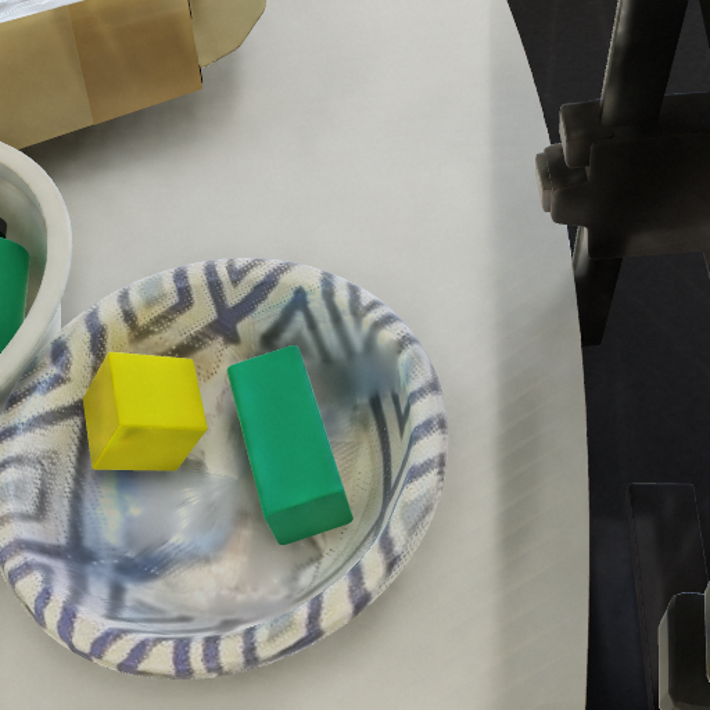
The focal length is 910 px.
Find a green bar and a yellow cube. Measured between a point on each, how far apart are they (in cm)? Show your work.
Green bar: at (282, 422), depth ≈ 30.5 cm
Yellow cube: at (140, 408), depth ≈ 30.2 cm
Gap across the image ≈ 4.7 cm
Depth gap = 30.5 - 30.2 = 0.3 cm
Distance = √(gap across the image² + depth gap²) = √(4.7² + 0.3²) = 4.7 cm
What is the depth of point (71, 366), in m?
0.32
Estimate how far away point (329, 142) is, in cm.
41.7
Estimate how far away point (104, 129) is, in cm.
44.0
